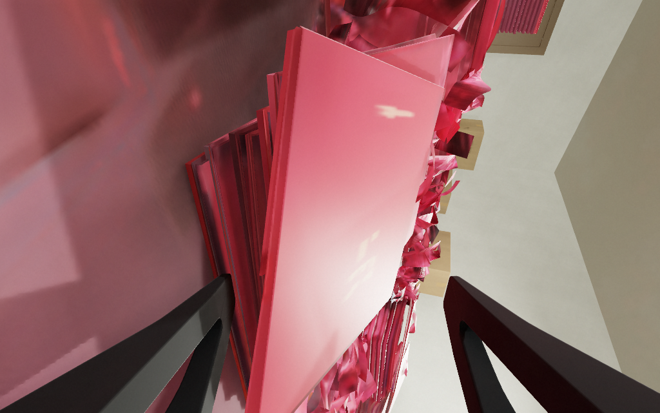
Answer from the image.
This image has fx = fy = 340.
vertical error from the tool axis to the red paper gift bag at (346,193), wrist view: up 29 millimeters
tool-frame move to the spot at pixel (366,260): right 14 millimeters, then down 19 millimeters, then forward 38 millimeters
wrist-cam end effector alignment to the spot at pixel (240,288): left 37 millimeters, then down 7 millimeters
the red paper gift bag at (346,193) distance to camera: 118 millimeters
